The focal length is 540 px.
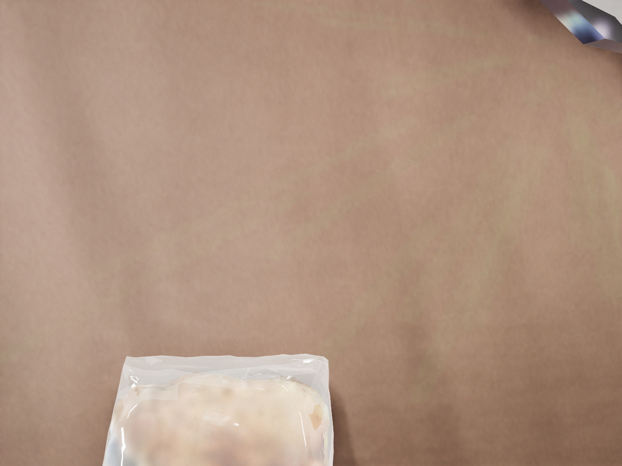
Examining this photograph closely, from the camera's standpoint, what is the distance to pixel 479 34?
0.18m

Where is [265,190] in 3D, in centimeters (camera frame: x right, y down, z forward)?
(-1.5, -1.4, 18.0)

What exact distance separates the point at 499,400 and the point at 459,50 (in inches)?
5.07

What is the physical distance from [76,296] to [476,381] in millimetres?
146

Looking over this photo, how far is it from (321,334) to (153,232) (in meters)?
0.07

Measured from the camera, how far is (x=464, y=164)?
0.609 feet

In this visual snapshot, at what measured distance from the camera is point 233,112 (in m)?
0.17

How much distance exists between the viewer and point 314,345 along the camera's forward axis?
19.3 cm

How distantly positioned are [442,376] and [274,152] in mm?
103

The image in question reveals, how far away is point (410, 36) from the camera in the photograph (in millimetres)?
176

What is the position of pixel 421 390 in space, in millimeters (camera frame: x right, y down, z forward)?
(41, 58, 200)

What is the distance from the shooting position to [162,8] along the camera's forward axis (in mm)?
166

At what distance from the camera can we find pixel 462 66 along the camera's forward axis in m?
0.18

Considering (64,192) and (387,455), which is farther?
(387,455)

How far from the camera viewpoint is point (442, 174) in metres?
0.19

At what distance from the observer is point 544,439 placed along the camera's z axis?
21.0cm

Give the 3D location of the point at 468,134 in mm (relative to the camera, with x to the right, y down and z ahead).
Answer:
(54, -34, 184)

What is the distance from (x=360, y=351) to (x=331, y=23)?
0.11m

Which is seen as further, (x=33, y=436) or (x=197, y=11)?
(x=33, y=436)

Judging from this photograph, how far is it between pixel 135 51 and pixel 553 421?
0.661ft
